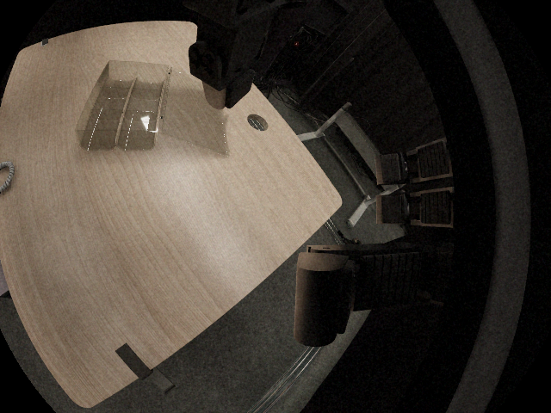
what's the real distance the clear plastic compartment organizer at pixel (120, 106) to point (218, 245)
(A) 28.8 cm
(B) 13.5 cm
A
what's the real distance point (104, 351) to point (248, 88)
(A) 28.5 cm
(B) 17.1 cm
A
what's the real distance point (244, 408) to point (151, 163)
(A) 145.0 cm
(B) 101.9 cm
B
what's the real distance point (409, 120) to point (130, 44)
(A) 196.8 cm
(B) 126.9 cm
A
